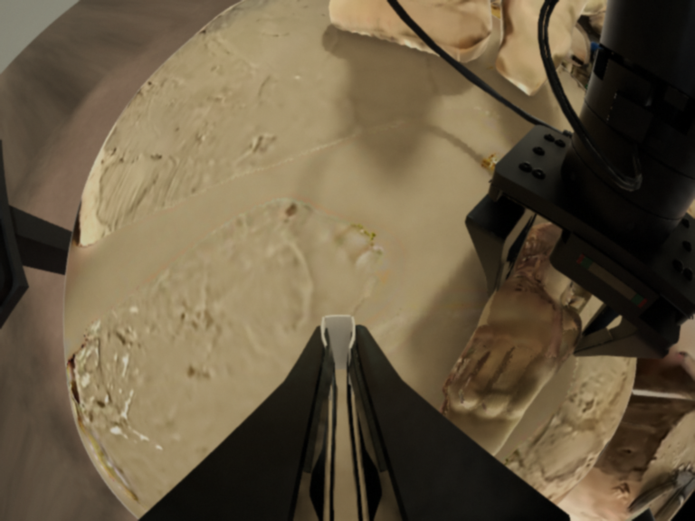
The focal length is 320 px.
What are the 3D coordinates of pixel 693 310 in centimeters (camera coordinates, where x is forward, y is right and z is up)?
(6.2, 12.3, -1.8)

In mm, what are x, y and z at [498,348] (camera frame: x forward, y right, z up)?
(141, 75, -44)

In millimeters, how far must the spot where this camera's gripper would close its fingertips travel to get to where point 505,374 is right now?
98

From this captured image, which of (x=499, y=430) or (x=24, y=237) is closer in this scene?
(x=499, y=430)

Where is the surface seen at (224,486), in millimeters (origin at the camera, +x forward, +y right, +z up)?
(33, -17, -31)

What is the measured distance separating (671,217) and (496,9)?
19.74 inches

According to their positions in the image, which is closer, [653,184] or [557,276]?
[653,184]

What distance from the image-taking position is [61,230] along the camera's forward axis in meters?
0.284

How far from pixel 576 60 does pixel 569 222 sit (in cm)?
47.6

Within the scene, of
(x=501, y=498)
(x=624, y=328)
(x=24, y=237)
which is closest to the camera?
(x=501, y=498)

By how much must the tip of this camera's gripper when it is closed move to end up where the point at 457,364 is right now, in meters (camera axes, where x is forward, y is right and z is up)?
(0.053, 0.060, -0.028)

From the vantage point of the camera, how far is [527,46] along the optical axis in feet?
0.582

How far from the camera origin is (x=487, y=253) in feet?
0.459

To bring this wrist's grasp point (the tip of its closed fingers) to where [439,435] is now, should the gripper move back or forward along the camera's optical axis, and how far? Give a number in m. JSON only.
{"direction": "back", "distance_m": 0.054}

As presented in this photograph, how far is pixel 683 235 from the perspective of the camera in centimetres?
7.9

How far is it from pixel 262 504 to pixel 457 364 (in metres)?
0.140

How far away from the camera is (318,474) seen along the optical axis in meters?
0.071

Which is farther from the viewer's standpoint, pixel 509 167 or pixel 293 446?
pixel 509 167

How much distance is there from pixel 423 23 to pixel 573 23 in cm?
12.4

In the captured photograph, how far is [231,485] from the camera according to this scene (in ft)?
0.108

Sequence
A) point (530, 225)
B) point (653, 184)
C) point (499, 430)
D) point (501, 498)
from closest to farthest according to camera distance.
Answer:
1. point (501, 498)
2. point (653, 184)
3. point (499, 430)
4. point (530, 225)

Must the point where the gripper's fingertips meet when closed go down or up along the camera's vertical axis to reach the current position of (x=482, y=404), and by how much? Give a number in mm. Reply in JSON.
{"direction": "down", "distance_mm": 47}

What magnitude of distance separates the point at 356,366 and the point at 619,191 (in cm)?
9.9

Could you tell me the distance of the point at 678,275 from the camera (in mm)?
69

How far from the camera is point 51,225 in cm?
26.3

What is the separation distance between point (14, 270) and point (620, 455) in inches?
30.77

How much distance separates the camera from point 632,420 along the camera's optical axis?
13.69 inches
